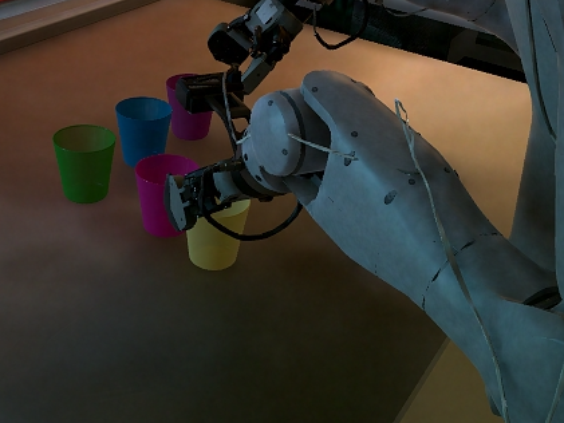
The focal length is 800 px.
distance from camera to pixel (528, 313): 50.8cm.
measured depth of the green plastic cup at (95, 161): 100.1cm.
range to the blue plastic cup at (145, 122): 108.1cm.
